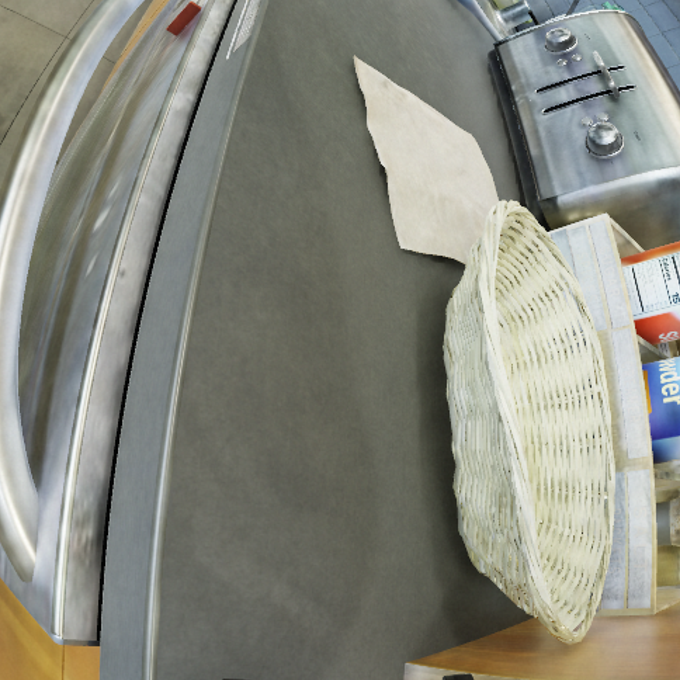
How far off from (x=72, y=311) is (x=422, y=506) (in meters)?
0.18

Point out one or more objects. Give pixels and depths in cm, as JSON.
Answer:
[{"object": "woven basket", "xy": [528, 467], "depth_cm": 28.9}]

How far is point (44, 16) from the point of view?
38.35 inches

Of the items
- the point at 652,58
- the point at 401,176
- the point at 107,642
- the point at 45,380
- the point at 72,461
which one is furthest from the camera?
the point at 652,58

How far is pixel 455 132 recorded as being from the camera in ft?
1.15

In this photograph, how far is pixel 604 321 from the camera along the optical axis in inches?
12.87

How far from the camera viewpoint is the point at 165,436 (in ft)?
0.43

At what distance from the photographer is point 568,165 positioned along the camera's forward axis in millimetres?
423

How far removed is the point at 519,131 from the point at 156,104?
389mm

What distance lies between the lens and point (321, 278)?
0.643ft

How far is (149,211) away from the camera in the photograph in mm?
193

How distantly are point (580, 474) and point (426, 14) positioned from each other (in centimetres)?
44.2

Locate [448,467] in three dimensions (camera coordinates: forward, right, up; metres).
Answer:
(0.236, 0.054, -0.062)

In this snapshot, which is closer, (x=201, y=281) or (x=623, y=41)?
(x=201, y=281)

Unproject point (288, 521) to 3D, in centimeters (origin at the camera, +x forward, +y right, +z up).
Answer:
(15.4, -1.7, -5.9)

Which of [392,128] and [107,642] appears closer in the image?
[107,642]

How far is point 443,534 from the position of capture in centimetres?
22.0

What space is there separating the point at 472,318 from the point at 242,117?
13.0 centimetres
